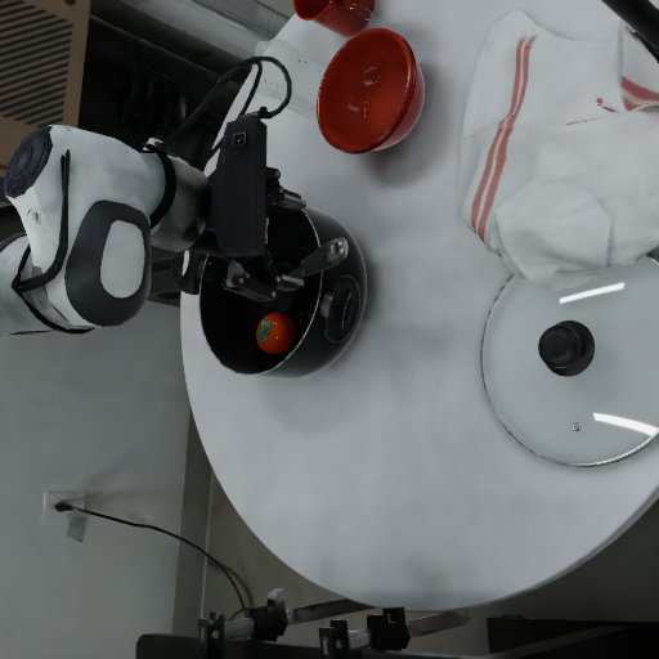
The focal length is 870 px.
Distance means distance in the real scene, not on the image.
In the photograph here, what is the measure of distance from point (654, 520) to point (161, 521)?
1308 millimetres

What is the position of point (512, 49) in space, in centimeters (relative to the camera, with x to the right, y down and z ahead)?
(22.0, -33.6, 104.9)

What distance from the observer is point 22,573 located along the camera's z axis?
2.074 m

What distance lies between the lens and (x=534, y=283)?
3.137 feet

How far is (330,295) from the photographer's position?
42.54 inches

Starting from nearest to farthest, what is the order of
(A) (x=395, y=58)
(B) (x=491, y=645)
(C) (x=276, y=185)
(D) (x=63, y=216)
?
(D) (x=63, y=216) < (C) (x=276, y=185) < (A) (x=395, y=58) < (B) (x=491, y=645)

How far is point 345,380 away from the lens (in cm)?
117.9

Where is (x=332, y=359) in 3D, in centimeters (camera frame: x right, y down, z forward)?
(0.4, 4.0, 116.4)

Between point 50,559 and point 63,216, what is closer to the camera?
point 63,216

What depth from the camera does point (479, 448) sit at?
40.12 inches

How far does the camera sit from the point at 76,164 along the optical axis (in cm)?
75.1

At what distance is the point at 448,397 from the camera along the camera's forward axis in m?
1.059

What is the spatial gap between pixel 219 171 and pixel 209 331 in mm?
427

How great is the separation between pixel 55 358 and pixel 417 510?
4.428 feet

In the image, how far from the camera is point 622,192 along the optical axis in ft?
2.889

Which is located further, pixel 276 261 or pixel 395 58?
pixel 276 261

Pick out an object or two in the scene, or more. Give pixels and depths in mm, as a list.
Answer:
- red tomato (281, 327): 1221 mm
- white towel (592, 121): 930 mm
- red bowl (362, 110): 1202 mm

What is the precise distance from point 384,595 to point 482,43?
0.700 meters
